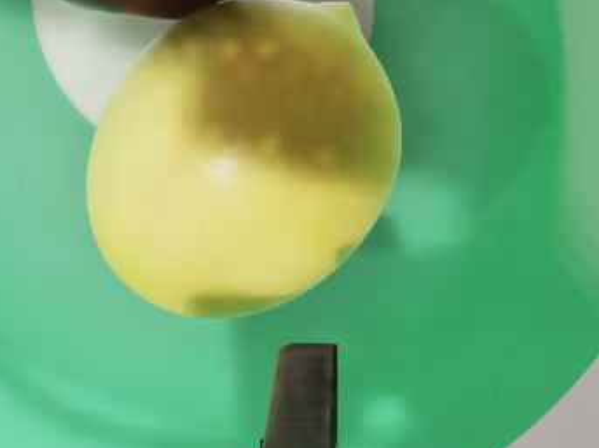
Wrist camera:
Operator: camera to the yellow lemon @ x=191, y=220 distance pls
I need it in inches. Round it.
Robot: Around 9 inches
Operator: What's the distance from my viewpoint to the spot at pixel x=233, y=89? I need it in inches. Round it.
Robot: Around 9 inches
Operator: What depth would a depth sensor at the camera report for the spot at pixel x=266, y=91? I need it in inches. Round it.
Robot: Around 9 inches
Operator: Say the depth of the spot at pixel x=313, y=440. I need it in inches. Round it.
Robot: Around 5 inches
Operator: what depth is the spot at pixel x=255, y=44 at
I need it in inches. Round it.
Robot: Around 9 inches
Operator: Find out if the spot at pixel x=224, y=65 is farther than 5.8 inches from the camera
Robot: Yes
